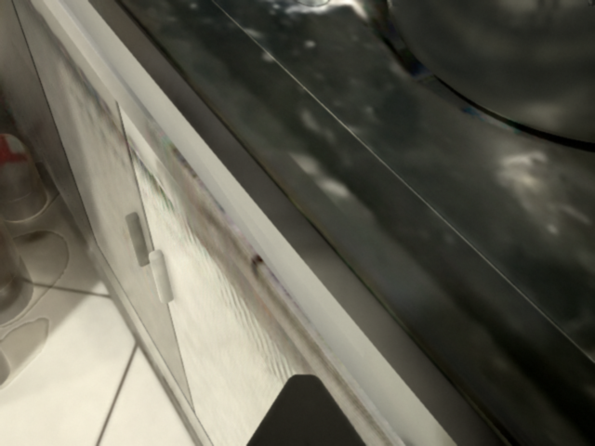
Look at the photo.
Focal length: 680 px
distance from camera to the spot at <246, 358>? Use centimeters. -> 60.2
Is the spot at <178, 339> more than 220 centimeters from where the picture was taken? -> nope
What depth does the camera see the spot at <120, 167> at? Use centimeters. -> 75.5
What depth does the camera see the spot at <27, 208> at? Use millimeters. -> 1508
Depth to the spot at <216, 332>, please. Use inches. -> 26.5
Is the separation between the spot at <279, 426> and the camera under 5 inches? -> yep
